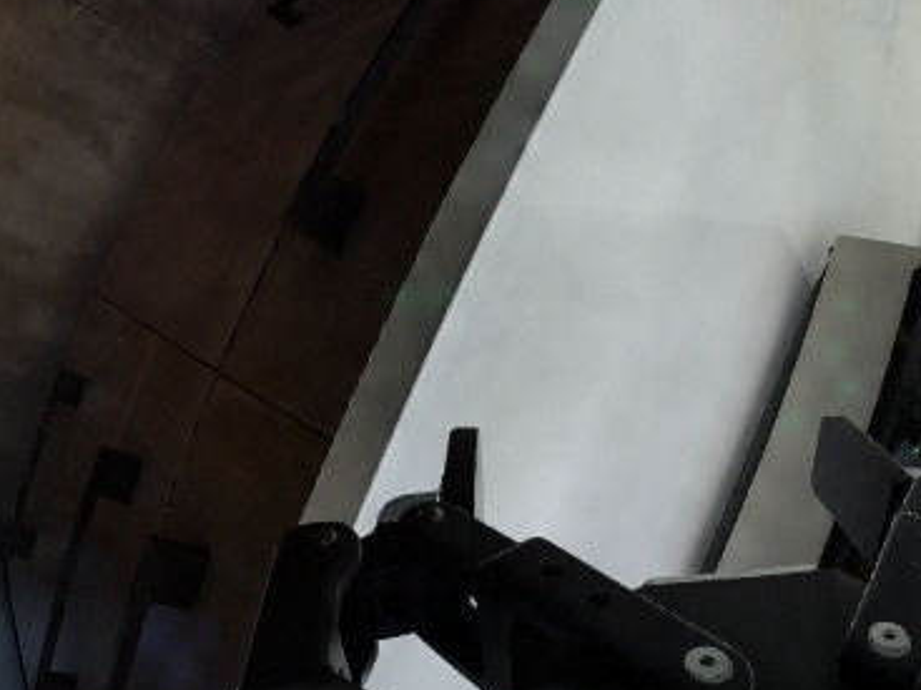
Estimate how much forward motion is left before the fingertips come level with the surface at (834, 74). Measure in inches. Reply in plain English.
The axial distance from the jaws to the surface at (834, 74) is 13.1 inches.
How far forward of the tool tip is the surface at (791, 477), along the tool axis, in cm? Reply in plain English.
In the pointing direction, the distance still to close between the jaws and the surface at (791, 477) is 18.9 centimetres.
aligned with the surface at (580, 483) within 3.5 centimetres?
No.
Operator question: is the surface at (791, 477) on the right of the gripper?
Yes.
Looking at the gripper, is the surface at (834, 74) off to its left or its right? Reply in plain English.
To grasp the surface at (834, 74), the jaws have to slide right.
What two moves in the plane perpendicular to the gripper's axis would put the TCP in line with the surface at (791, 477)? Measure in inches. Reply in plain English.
Aligning the claw with the surface at (791, 477) in the end effector's frame takes 5.6 inches right and 4.8 inches down.
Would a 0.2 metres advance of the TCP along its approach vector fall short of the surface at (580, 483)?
No.
